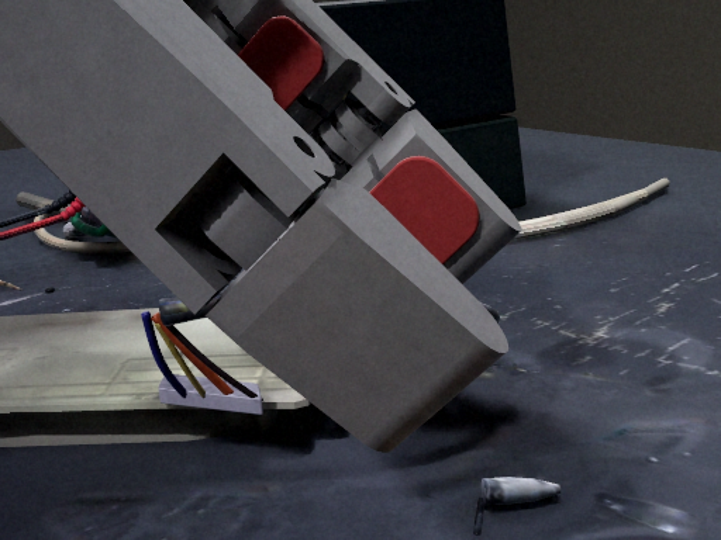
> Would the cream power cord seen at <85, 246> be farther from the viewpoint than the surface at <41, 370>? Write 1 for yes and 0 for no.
1
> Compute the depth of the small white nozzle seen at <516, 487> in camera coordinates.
The depth of the small white nozzle seen at <516, 487> is 9.9 in.
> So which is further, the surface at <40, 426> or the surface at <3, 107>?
Of the pair the surface at <40, 426> and the surface at <3, 107>, the one farther out is the surface at <40, 426>.
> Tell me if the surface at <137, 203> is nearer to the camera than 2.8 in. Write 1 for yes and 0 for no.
0
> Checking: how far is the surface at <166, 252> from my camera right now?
The z-distance from the camera to the surface at <166, 252> is 7.1 in.
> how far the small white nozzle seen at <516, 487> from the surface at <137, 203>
The surface at <137, 203> lies at a distance from the small white nozzle seen at <516, 487> of about 5.2 in.
